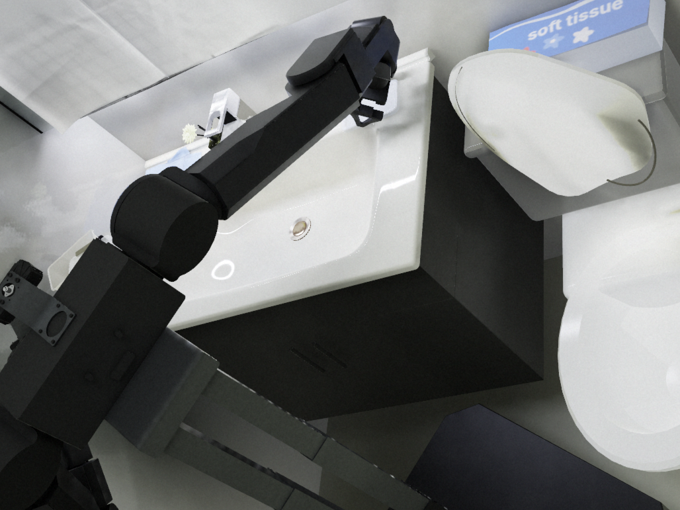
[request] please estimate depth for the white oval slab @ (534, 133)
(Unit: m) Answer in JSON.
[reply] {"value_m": 1.89}
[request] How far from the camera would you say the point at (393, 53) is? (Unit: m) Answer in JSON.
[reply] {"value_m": 1.87}
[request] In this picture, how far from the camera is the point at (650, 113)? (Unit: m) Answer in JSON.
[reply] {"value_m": 1.85}
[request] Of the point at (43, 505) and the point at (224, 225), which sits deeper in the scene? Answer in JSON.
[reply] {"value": "point at (224, 225)"}
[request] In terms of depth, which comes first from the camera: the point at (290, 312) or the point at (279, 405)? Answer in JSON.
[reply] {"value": "point at (290, 312)"}
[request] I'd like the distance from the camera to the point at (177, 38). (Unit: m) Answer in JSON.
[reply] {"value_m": 1.88}
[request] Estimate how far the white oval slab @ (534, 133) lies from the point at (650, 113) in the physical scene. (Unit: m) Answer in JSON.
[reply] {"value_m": 0.21}
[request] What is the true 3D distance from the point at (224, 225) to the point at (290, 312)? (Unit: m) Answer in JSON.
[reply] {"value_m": 0.39}
